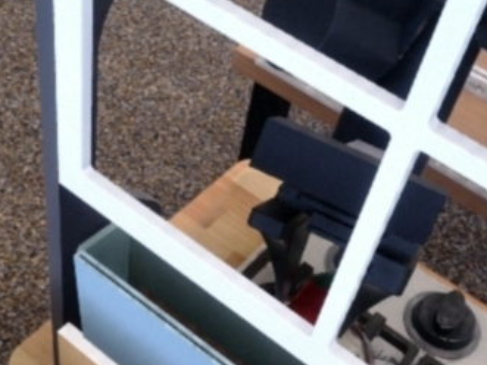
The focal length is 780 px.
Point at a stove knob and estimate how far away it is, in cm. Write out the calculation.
Pixel: (437, 325)
Edge pixels: (411, 320), (475, 320)
Apparent span = 475 - 411 = 64 px
True span ≈ 4.7 cm
Distance = focal length × true span / apparent span = 780 × 4.7 / 64 = 57.3 cm
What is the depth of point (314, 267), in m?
0.610
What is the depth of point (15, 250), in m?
1.244
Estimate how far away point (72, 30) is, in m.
0.288
